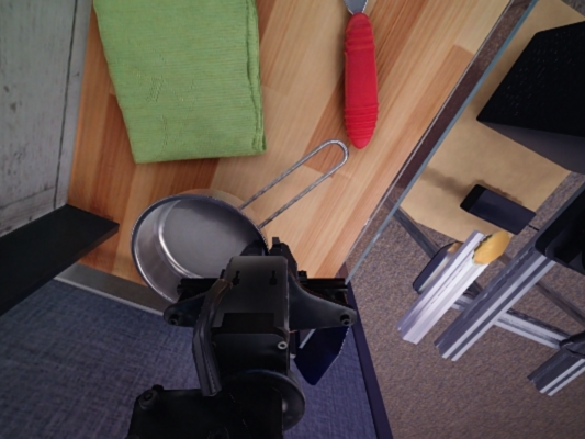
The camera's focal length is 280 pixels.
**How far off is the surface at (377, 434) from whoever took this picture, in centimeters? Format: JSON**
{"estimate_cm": 28.0}

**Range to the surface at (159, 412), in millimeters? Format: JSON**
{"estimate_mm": 80}

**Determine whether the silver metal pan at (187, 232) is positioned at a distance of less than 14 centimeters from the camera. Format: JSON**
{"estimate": false}

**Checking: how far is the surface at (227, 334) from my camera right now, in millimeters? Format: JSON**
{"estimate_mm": 88}

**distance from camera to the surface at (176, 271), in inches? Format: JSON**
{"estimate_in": 8.9}

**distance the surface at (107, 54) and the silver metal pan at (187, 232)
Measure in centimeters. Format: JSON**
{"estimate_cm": 13.0}

